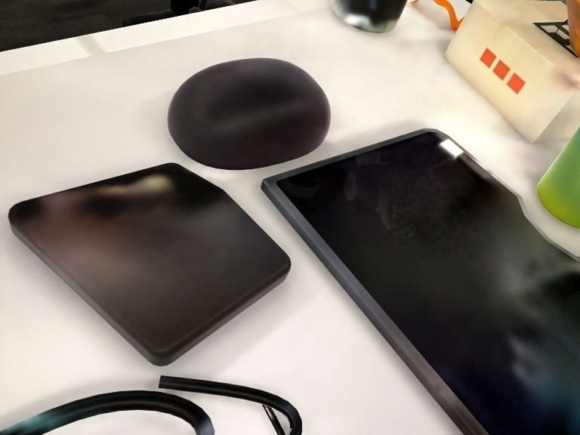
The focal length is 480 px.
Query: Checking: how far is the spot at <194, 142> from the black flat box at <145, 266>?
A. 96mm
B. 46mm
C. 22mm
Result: A
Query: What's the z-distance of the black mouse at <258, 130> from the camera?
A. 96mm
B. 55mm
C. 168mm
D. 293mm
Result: D
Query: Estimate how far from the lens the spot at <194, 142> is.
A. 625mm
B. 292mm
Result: B
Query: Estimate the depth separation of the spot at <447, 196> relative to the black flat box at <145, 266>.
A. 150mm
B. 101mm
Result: B
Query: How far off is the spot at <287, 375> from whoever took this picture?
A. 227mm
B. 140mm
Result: A
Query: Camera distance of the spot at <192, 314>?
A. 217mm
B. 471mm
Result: A
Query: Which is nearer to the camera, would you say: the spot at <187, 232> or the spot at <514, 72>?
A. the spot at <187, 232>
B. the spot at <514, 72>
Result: A
